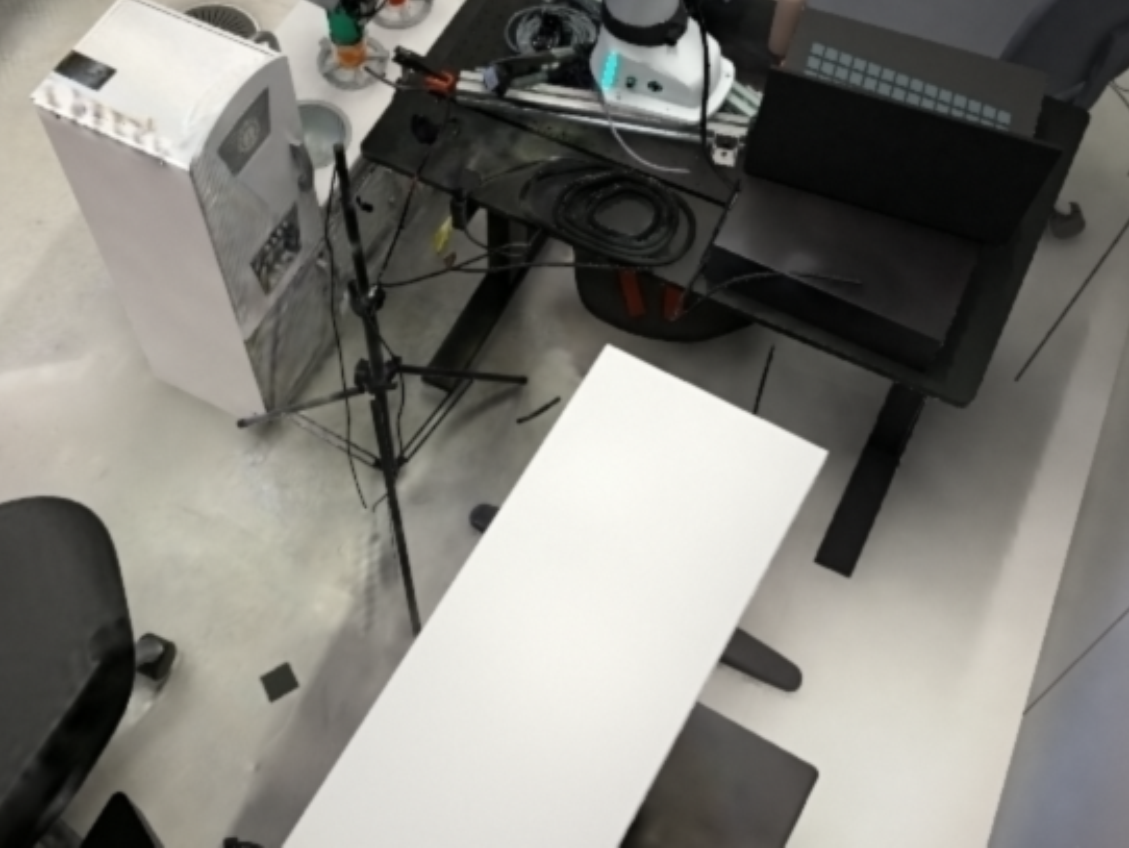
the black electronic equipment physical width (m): 0.38
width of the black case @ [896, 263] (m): 0.18
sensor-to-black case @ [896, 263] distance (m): 1.99
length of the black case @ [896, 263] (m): 0.34
